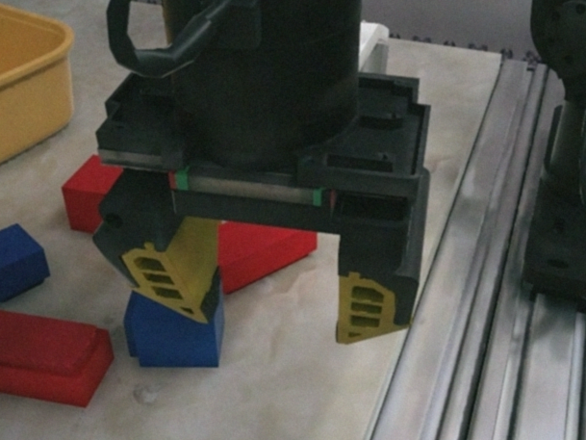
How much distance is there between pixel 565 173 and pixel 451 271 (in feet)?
0.291

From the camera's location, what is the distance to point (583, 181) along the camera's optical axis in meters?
0.368

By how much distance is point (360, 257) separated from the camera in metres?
0.212

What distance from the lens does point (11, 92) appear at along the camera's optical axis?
47.6 cm

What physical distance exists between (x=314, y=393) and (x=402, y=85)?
0.538 feet

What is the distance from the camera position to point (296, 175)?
0.678 feet

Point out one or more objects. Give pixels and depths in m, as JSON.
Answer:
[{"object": "red toy brick", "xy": [72, 378], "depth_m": 0.321}, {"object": "small blue toy brick", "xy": [0, 274], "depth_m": 0.377}]

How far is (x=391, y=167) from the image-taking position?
0.201m

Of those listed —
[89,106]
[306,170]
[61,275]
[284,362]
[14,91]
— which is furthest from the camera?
[89,106]

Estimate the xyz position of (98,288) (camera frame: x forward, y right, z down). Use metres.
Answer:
(0.398, -0.107, 0.038)

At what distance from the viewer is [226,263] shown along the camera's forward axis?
37.6cm

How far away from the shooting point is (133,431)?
321 mm

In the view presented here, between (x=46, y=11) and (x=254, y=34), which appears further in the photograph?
(x=46, y=11)

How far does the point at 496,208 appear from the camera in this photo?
19.82 inches

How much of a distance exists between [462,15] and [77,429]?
0.578m

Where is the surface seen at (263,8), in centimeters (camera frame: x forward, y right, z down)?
(17.7, -0.7, -5.2)

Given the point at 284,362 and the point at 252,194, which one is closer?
the point at 252,194

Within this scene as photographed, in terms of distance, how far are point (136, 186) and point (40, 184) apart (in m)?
0.272
